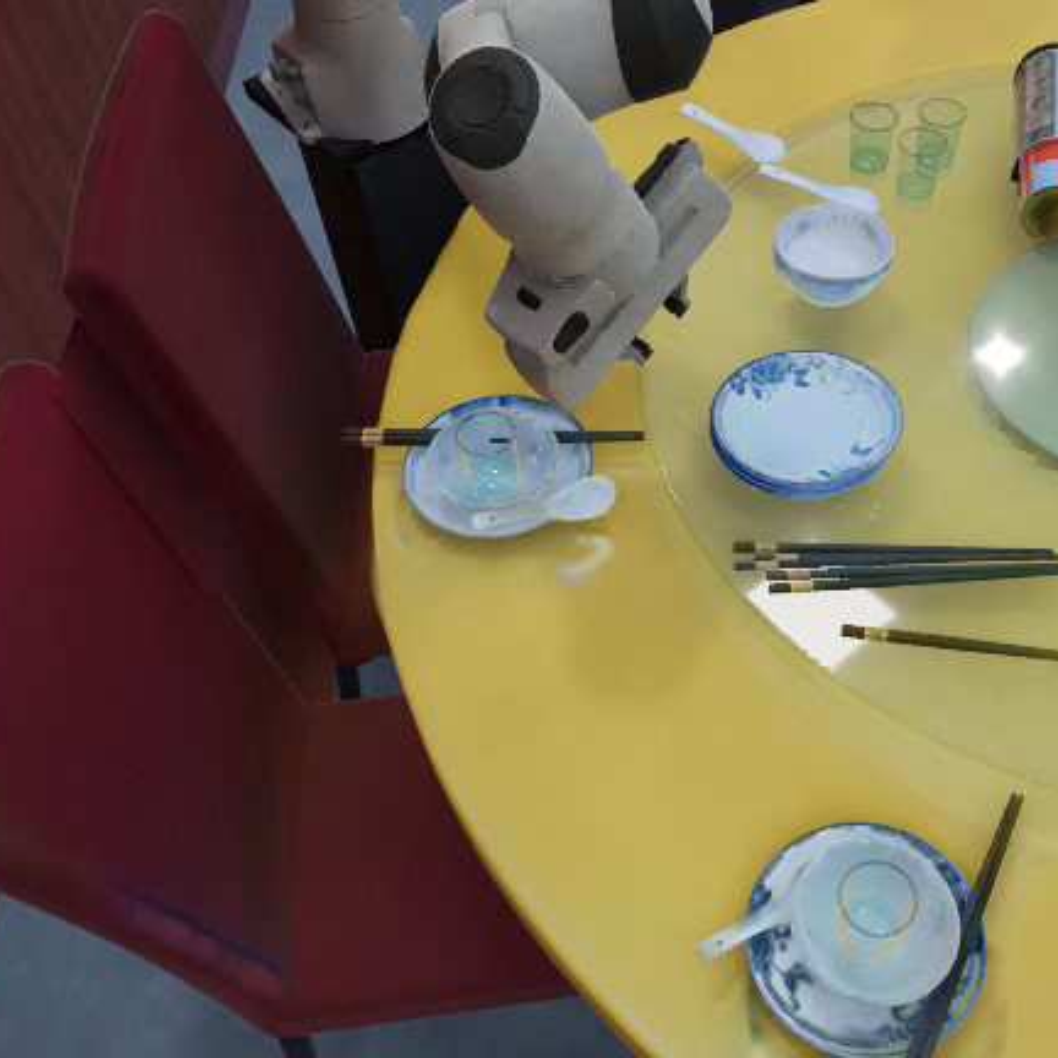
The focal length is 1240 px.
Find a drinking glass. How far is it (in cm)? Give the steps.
Position in the image: (868, 912)
Edge pixels: (877, 860), (877, 964)
Size in the image = 964 - 860 = 104 px
Physical size ≈ 7.2 cm
Depth = focal length · physical size / size in the image = 1240 · 7.2 / 104 = 85.8 cm
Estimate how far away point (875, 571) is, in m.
1.008
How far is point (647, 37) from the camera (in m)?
0.742
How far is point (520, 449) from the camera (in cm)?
110.2
